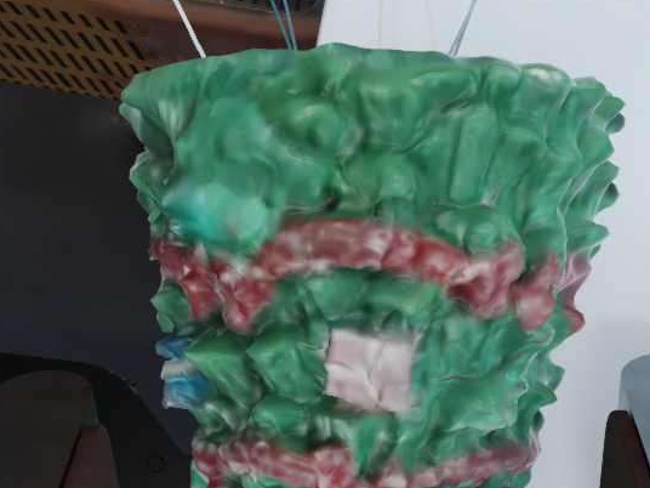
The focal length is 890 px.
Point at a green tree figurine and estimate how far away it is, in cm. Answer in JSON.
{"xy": [408, 283], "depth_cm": 14.6}
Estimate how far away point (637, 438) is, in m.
0.15
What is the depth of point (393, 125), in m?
0.14
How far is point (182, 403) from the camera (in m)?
0.18
